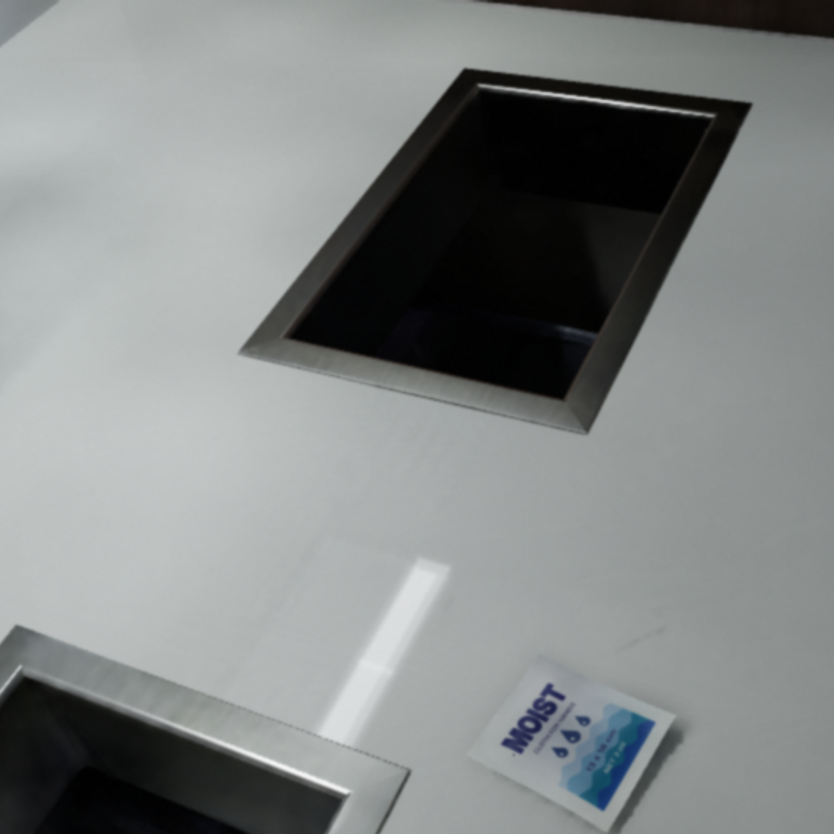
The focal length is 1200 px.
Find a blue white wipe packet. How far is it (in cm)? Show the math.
Location: (556, 713)
Edges: (506, 700), (641, 774)
Size in pixels = √((641 - 506)² + (774 - 700)²) = 154 px
Real size ≈ 5.8 cm
Depth = focal length × real size / size in pixels = 1200 × 5.8 / 154 = 45.2 cm
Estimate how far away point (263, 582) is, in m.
0.509
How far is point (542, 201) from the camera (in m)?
0.911
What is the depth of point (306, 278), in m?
0.647
